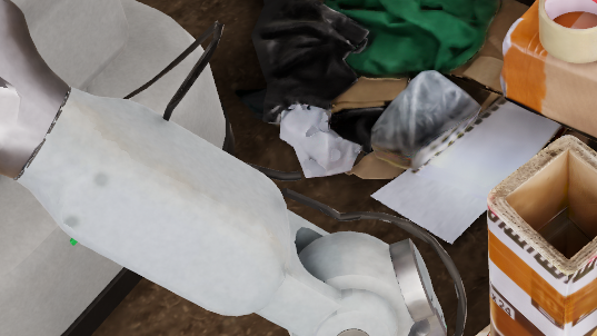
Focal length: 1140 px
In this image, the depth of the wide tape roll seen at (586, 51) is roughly 4 feet.
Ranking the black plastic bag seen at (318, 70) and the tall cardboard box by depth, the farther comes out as the black plastic bag.
